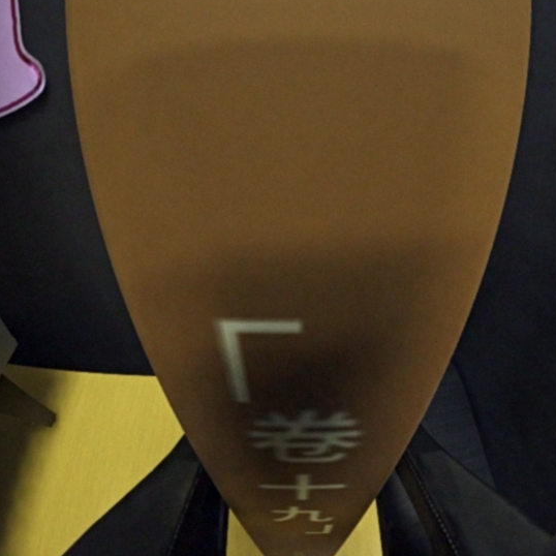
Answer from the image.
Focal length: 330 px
- Depth-wise, the brown book seen at x=303, y=351 or the spot at x=16, y=334: which comes first? Use a full sentence.
- Depth-wise, of the brown book seen at x=303, y=351 and the spot at x=16, y=334, the nearer is the brown book seen at x=303, y=351.
- Straight-line distance, the spot at x=69, y=310 to the brown book seen at x=303, y=351? Use a full sentence.
- The 3D distance between the spot at x=69, y=310 and the brown book seen at x=303, y=351 comes to 57.3 cm.
- how far away is the spot at x=283, y=547 from the camera in this shot
Use a full sentence.
- The spot at x=283, y=547 has a depth from the camera of 12.3 cm.
- Tell me the distance from the camera to the spot at x=69, y=310. Use a full sentence.
- The scene depth at the spot at x=69, y=310 is 48.7 cm.
- I want to know how far the spot at x=87, y=314 is from the camera. Use a full sentence.
- The spot at x=87, y=314 appears at a camera distance of 50.4 cm.
- Quick one: depth of the spot at x=420, y=453? Use a full sentence.
- The range from the camera to the spot at x=420, y=453 is 6.1 cm.
- How far is the spot at x=541, y=515 to the spot at x=25, y=503? Use a full sentence.
- The Euclidean distance from the spot at x=541, y=515 to the spot at x=25, y=503 measures 104.3 cm.
